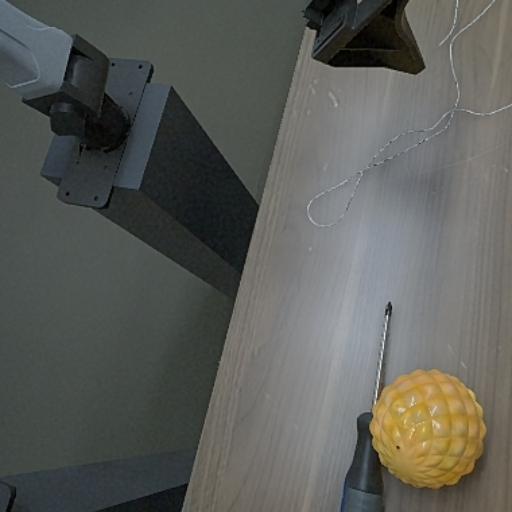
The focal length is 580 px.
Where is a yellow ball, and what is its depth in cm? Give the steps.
Pixel: (435, 443)
Edges: (384, 464), (473, 393)
Span in the image = √((473 − 384)² + (464 − 393)²) = 114 px
Actual span ≈ 9.2 cm
Depth = focal length × actual span / span in the image = 580 × 9.2 / 114 = 46.8 cm
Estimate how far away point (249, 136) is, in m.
1.664
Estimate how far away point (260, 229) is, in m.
0.617
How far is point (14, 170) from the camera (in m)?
1.831
